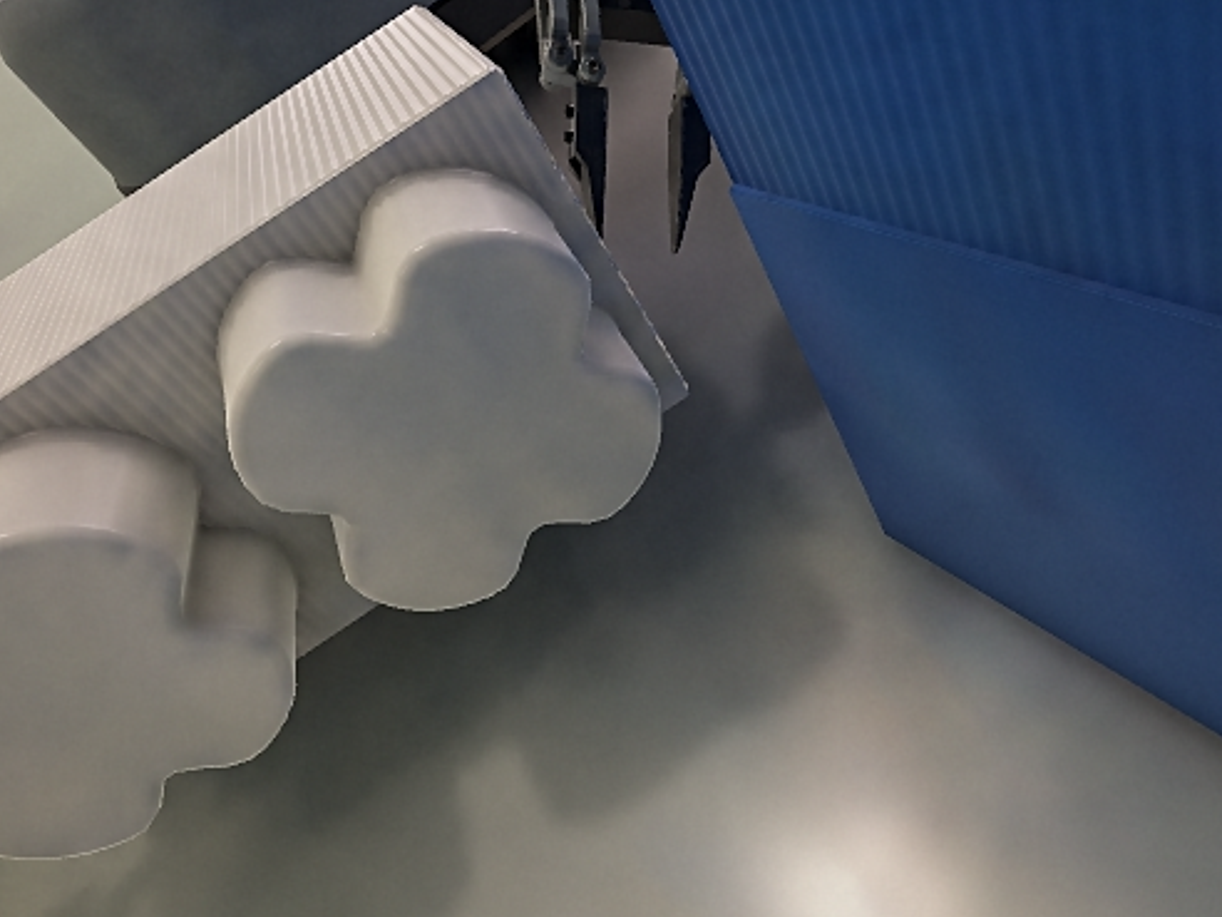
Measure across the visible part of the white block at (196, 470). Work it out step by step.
Physical size ≈ 19.8 cm
Endpoints: (49, 248), (315, 648)
Apparent size = √((315 − 49)² + (648 − 248)²) = 480 px
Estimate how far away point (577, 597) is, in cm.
38.9
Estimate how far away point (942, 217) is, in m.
0.19
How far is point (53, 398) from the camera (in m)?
0.29
